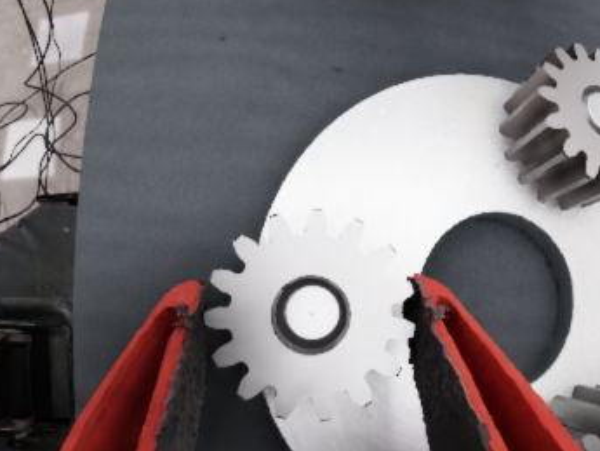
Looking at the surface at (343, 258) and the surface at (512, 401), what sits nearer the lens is the surface at (512, 401).
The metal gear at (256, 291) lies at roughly 8.7 centimetres from the camera.
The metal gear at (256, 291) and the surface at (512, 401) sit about 5.1 centimetres from each other.
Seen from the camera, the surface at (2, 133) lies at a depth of 106.5 centimetres.
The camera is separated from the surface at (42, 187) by 101.6 centimetres.
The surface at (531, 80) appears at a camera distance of 10.8 centimetres.
